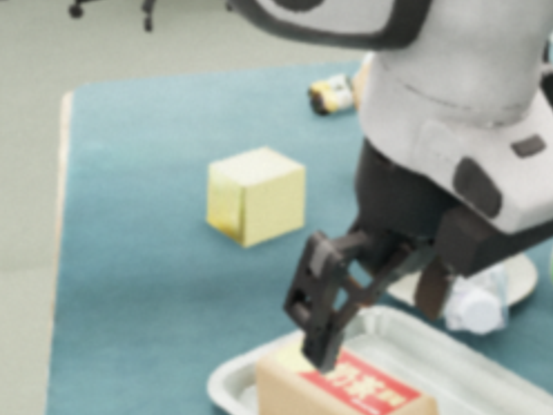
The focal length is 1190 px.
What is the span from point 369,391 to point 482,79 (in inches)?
10.83

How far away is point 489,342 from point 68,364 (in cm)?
32.7

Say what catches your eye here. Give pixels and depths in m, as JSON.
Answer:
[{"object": "yellow cube", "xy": [264, 195], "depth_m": 1.089}]

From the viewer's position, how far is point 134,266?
107.7 centimetres

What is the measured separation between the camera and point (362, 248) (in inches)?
25.89

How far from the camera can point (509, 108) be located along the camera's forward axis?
23.09 inches

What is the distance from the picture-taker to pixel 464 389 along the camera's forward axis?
86.9cm

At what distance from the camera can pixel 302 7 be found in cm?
55.0

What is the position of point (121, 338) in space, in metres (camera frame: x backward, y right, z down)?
(-0.967, -0.123, 0.104)

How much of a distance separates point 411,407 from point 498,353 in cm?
17.9

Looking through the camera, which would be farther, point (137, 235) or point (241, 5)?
point (137, 235)

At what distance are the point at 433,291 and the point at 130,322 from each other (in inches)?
12.74

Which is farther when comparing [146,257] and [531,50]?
[146,257]

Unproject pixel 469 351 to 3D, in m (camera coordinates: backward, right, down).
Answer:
(-0.886, 0.144, 0.107)

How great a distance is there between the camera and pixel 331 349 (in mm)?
698

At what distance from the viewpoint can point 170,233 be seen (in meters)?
1.13

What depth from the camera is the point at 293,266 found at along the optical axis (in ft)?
3.48
